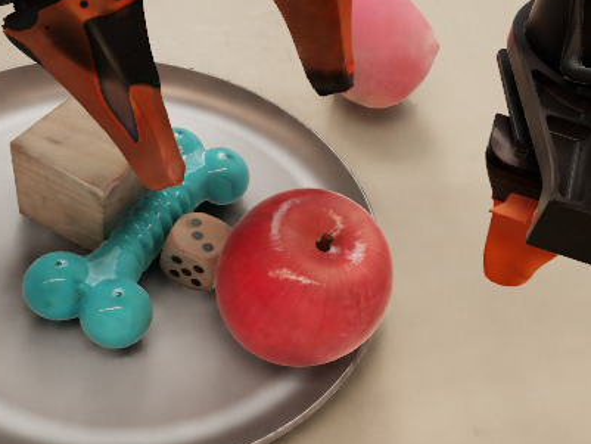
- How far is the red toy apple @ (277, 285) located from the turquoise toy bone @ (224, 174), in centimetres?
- 10.5 cm
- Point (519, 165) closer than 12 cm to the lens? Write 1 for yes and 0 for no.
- 0
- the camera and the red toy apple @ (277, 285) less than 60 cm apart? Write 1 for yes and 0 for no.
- 1
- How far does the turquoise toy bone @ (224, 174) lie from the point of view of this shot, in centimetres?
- 34.2 cm
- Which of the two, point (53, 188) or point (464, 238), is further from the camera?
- point (464, 238)
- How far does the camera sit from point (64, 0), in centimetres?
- 19.7 cm
